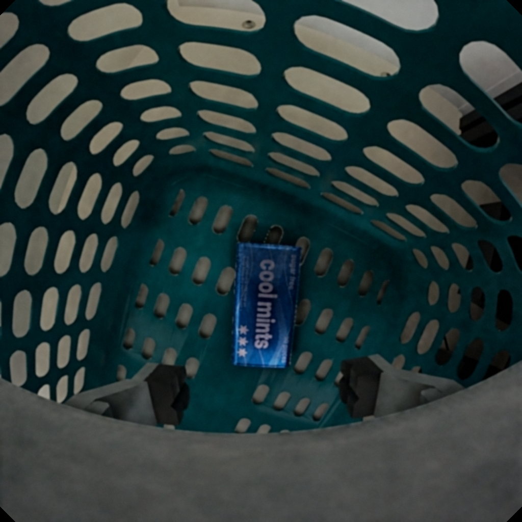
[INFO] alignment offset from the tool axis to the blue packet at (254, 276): 0.4 cm to the left, 3.4 cm up
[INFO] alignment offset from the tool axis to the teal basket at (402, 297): 10.3 cm to the right, 1.6 cm up
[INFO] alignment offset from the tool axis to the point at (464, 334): 11.0 cm to the right, 0.5 cm up
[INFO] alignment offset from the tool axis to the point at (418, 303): 10.6 cm to the right, 1.5 cm up
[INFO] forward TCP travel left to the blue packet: 6.0 cm
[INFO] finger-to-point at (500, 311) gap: 22.0 cm
